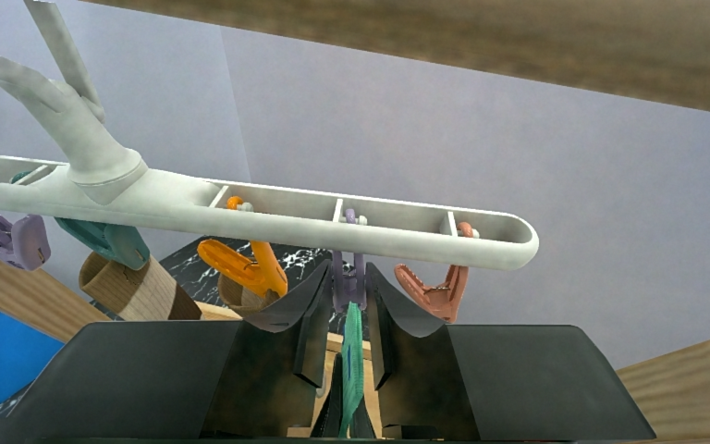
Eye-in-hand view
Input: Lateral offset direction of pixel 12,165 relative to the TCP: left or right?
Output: Left, as far as I can tell.
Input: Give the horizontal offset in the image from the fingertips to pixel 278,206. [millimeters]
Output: It's 34 millimeters left.
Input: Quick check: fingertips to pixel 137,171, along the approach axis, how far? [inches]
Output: About 0.2 inches along the axis.
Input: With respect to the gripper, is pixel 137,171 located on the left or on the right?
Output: Easy: left.
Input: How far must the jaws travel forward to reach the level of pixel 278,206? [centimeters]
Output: About 0.6 centimeters.
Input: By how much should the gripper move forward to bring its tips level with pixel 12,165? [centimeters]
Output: Estimated 2.0 centimeters.
